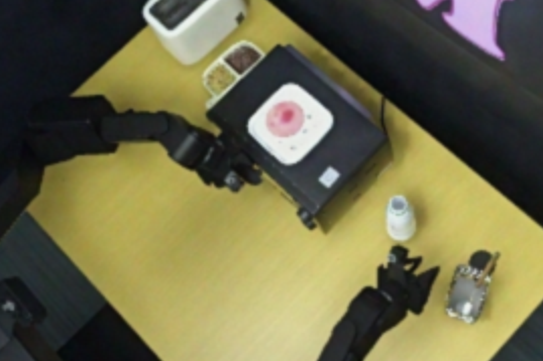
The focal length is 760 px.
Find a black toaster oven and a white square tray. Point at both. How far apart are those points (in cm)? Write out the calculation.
Black toaster oven: at (344, 144), depth ≈ 159.1 cm
White square tray: at (315, 128), depth ≈ 160.7 cm
Gap in the image plane ≈ 6.9 cm
Depth gap = 160.7 - 159.1 = 1.6 cm
Distance = √(gap in the image plane² + depth gap²) = √(6.9² + 1.6²) = 7.1 cm
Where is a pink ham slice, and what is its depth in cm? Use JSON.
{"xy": [287, 115], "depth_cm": 162.1}
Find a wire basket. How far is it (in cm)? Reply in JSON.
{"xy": [465, 293], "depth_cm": 164.7}
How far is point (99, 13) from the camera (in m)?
2.524
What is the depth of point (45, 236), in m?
2.619
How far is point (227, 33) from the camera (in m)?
1.913
